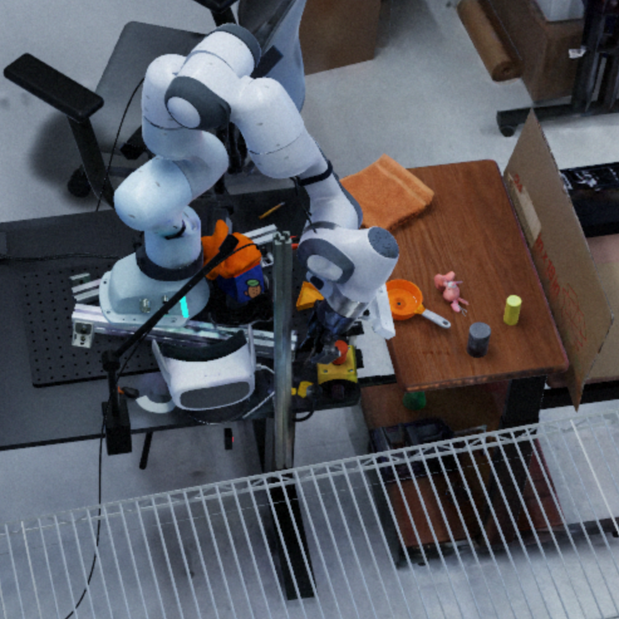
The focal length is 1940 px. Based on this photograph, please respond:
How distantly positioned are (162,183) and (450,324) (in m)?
0.689

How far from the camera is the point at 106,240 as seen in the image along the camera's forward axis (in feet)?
13.534

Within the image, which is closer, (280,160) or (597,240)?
(280,160)

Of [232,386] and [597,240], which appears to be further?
[597,240]

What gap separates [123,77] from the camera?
189.44 inches

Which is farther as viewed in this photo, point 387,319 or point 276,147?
point 387,319

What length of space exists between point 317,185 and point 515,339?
1.993ft

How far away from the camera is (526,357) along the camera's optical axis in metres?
3.926

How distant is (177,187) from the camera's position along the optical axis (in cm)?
365.3

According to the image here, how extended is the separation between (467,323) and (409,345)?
0.136 metres

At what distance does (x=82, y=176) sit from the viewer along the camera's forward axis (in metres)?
5.166

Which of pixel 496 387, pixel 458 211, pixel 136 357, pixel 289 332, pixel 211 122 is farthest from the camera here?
pixel 496 387

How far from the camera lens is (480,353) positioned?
391.0 cm

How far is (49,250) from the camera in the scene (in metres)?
4.103

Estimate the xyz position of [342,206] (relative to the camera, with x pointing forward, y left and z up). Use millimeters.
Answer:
(3626, -61, 192)

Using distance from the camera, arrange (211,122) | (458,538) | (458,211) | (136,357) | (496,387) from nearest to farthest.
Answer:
(211,122)
(136,357)
(458,211)
(458,538)
(496,387)

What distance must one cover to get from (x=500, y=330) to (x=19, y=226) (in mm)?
1050

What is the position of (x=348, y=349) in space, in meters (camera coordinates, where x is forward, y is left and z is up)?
(3.878, -0.078, -0.080)

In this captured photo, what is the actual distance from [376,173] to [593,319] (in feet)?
2.045

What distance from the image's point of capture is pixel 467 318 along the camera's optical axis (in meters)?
3.988

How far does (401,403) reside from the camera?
4715 millimetres

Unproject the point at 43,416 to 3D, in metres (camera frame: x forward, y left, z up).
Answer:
(3.817, 0.526, -0.211)

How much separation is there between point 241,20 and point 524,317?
1183 millimetres
